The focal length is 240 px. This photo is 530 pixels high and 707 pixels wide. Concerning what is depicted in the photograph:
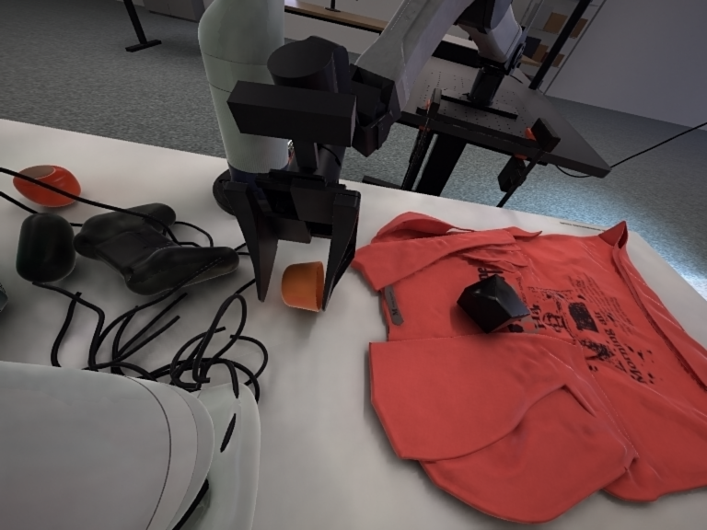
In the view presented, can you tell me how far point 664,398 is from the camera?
0.941ft

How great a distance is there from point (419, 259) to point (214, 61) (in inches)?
13.44

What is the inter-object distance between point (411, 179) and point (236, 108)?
67.25 inches

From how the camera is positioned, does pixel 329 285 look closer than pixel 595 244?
Yes

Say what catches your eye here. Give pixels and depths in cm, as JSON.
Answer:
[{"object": "red shirt", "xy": [515, 386], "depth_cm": 25.4}, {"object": "orange cup", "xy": [302, 288], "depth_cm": 26.0}, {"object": "black faceted block", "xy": [493, 292], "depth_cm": 28.7}]

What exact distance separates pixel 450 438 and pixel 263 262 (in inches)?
9.65

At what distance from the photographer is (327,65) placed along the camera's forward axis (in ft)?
0.648

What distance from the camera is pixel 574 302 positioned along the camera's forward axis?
14.54 inches

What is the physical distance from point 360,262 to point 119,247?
275 millimetres

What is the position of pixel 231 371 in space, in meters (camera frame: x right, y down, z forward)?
(-0.097, 0.085, 0.192)

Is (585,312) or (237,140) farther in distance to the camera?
(585,312)

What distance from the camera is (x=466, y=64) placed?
3.459 feet

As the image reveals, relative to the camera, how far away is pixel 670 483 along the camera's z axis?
233mm

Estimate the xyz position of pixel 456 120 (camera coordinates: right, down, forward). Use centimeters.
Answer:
(22.8, -32.2, 53.4)

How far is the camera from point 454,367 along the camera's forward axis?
26.5cm

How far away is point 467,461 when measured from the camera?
0.210 m

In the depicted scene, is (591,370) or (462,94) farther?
(462,94)

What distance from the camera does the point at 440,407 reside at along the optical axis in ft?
0.772
